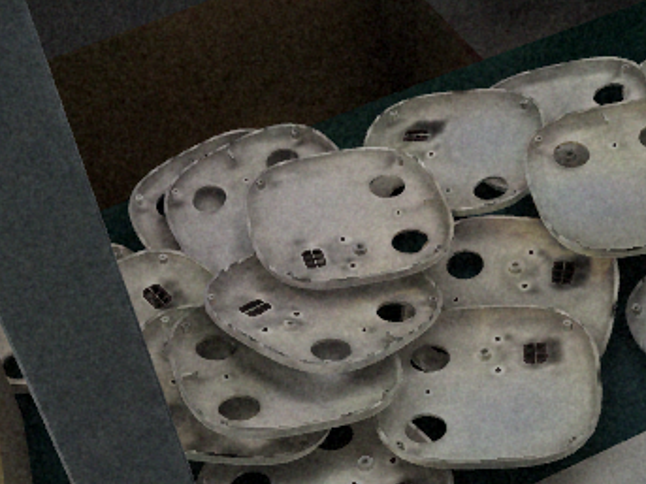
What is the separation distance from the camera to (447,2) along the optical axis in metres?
2.270

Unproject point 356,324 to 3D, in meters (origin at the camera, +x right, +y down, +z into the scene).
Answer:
(0.017, 0.041, 0.691)

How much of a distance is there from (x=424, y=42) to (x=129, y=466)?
2.963 feet

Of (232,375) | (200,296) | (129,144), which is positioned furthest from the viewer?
(129,144)

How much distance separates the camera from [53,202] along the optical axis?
1.325ft

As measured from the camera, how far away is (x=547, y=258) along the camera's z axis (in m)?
0.734

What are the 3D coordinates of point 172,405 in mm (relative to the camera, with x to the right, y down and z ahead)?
(-76, 83, 706)

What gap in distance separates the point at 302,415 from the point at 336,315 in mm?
69

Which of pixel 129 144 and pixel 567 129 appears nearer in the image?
pixel 567 129

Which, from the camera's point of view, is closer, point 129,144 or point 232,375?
point 232,375

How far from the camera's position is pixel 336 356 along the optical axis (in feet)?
2.248

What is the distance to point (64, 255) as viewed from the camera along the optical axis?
1.367ft

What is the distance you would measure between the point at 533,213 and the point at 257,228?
0.511 ft

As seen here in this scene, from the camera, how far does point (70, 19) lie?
7.887ft

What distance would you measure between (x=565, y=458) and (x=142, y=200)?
0.958 feet

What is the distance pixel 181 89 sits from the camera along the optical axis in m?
1.417

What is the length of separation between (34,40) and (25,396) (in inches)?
15.52

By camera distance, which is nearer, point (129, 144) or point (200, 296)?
point (200, 296)

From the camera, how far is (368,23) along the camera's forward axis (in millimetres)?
1442

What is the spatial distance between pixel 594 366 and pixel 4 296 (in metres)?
0.337

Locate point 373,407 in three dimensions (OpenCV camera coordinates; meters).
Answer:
(0.023, 0.076, 0.641)

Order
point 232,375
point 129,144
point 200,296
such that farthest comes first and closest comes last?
point 129,144
point 200,296
point 232,375

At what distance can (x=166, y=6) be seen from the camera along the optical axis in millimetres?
2389
